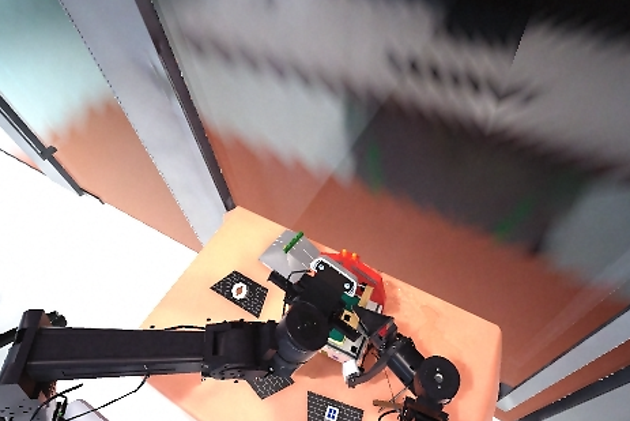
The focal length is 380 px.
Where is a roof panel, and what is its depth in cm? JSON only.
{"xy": [248, 300], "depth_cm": 91.0}
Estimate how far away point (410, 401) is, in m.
0.620
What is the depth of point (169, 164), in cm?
112.2
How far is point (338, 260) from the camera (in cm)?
75.1
